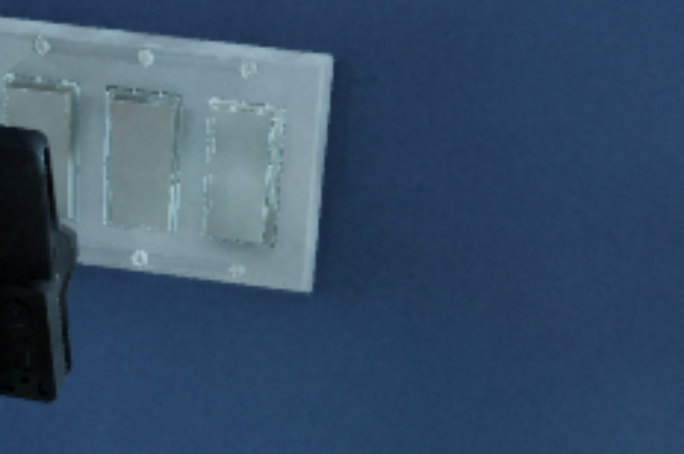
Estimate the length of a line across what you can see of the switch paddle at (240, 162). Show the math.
Physical span: about 6.0 cm
Endpoints: (235, 238), (244, 109)
Span in the image = sqrt((244 - 235)^2 + (238 - 109)^2) = 129 px
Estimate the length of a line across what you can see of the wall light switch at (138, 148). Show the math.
Physical span: about 11.1 cm
Endpoints: (125, 268), (152, 35)
Span in the image = sqrt((152 - 125)^2 + (268 - 35)^2) = 235 px
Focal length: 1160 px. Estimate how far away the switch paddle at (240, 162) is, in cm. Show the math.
Depth = focal length * physical span / span in the image = 1160 * 6.0 / 129 = 54.0 cm
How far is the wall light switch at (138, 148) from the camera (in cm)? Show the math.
Depth = focal length * physical span / span in the image = 1160 * 11.1 / 235 = 54.8 cm
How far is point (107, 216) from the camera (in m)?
0.53
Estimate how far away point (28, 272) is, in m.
0.38
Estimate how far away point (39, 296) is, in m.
0.38
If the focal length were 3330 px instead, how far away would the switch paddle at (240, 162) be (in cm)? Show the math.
Depth = focal length * physical span / span in the image = 3330 * 6.0 / 129 = 154.9 cm
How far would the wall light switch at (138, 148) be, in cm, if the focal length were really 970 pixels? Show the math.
Depth = focal length * physical span / span in the image = 970 * 11.1 / 235 = 45.8 cm
